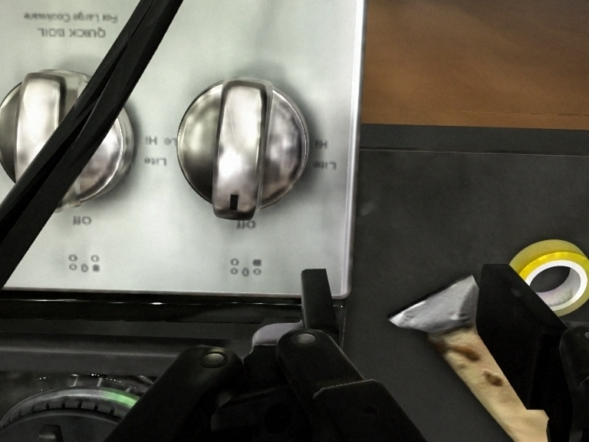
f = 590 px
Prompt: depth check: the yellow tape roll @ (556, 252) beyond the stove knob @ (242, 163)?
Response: Yes.

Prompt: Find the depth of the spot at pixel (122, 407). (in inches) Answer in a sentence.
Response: The picture puts the spot at pixel (122, 407) at a depth of 12.4 in.

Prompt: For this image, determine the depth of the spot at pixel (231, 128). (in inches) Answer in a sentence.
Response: The camera is separated from the spot at pixel (231, 128) by 7.8 in.

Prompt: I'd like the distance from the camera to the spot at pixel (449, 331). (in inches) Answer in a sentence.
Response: In camera coordinates, the spot at pixel (449, 331) has a depth of 14.0 in.

